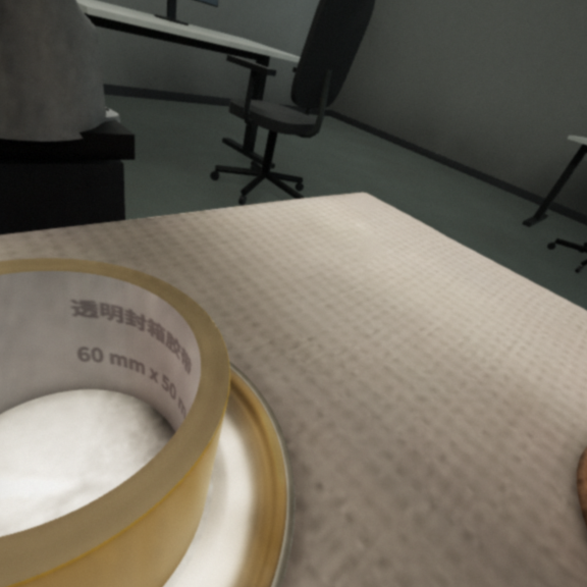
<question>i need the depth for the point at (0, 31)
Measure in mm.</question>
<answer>about 260 millimeters</answer>
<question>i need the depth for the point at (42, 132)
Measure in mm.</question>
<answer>about 298 millimeters</answer>
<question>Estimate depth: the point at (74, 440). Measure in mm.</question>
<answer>about 127 millimeters</answer>
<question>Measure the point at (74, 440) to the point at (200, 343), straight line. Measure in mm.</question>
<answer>about 70 millimeters</answer>
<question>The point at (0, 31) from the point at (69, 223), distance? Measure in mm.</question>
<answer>about 150 millimeters</answer>
